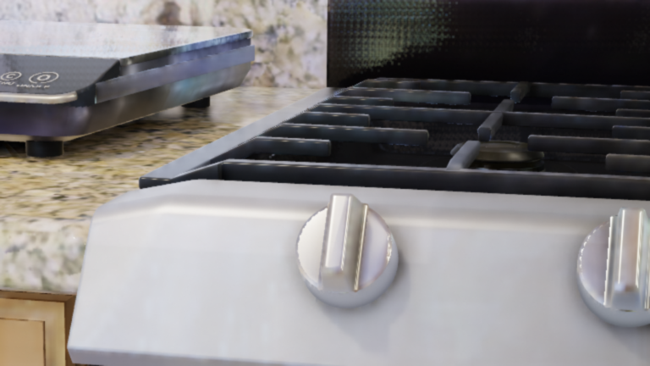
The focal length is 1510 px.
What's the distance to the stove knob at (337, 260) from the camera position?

Around 65.7 centimeters.

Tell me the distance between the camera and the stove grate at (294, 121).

Approximately 95.1 centimeters.

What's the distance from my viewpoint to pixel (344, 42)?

The camera is 123.8 centimeters from pixel (344, 42).

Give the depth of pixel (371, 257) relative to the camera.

Around 67.4 centimeters.

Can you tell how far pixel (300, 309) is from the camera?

I'd say 69.0 centimeters.

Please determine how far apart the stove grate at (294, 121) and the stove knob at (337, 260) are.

roughly 30.4 centimeters

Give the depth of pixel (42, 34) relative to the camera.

About 117.4 centimeters from the camera.

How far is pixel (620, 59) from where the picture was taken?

119.5 centimeters, roughly.

